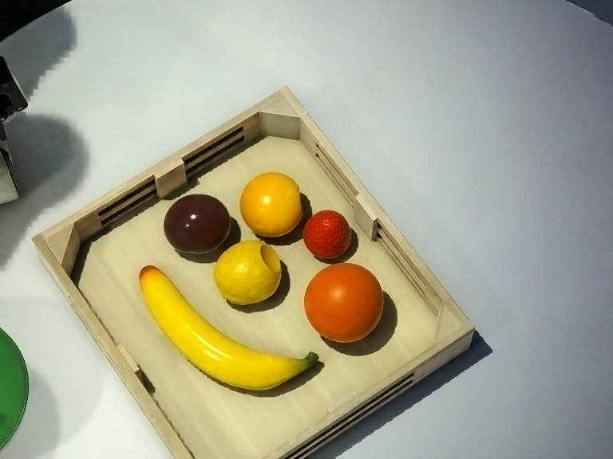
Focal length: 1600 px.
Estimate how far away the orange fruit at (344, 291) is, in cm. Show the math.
Physical span: about 7.1 cm
Edge pixels: (344, 262), (344, 342)
Span in the image = 342 - 262 = 80 px
Distance from the camera = focal length * physical span / span in the image = 1600 * 7.1 / 80 = 142.0 cm
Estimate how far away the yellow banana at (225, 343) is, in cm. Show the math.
Physical span: about 15.2 cm
Edge pixels: (144, 300), (289, 378)
Span in the image = sqrt((289 - 144)^2 + (378 - 300)^2) = 165 px
Distance from the camera = focal length * physical span / span in the image = 1600 * 15.2 / 165 = 147.4 cm
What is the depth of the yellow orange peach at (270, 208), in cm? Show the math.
Physical span: about 6.0 cm
Edge pixels: (266, 172), (274, 236)
Span in the image = sqrt((274 - 266)^2 + (236 - 172)^2) = 64 px
Distance from the camera = focal length * physical span / span in the image = 1600 * 6.0 / 64 = 150.0 cm
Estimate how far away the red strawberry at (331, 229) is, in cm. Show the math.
Physical span: about 4.5 cm
Edge pixels: (310, 251), (344, 217)
Span in the image = sqrt((344 - 310)^2 + (251 - 217)^2) = 48 px
Distance from the camera = focal length * physical span / span in the image = 1600 * 4.5 / 48 = 150.0 cm
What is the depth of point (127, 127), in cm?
156.6
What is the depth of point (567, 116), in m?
1.574
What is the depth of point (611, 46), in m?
1.607
